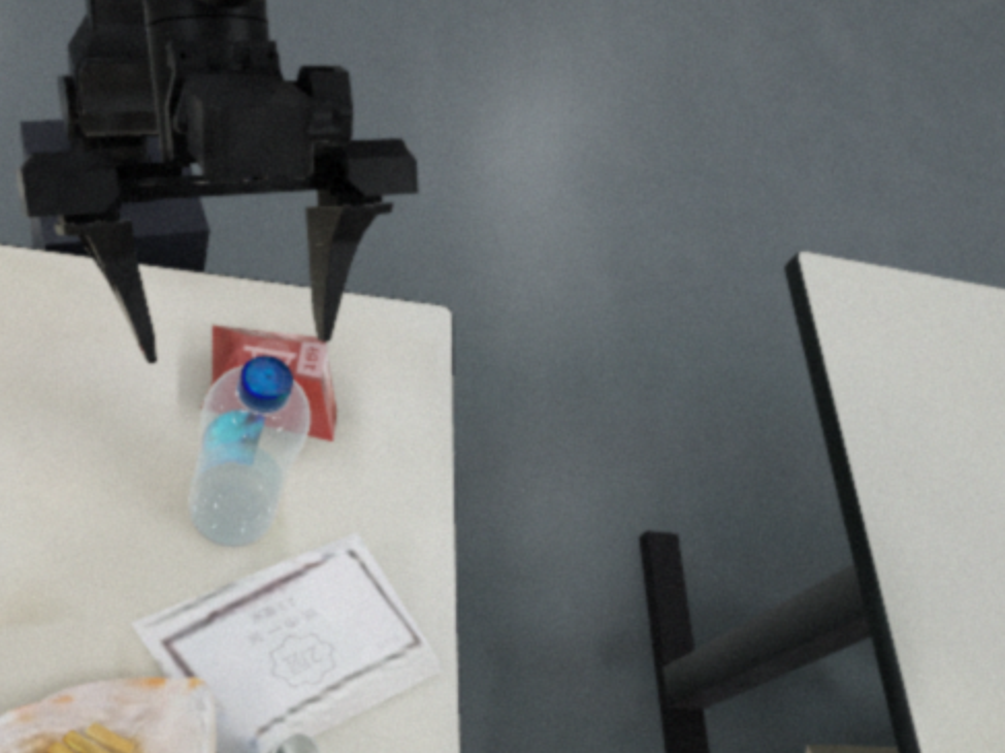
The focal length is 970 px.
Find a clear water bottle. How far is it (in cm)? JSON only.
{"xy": [238, 508], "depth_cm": 66.8}
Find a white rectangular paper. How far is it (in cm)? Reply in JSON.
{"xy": [316, 619], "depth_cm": 72.0}
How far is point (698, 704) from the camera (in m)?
1.524
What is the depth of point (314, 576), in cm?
73.6
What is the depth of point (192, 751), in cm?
59.3
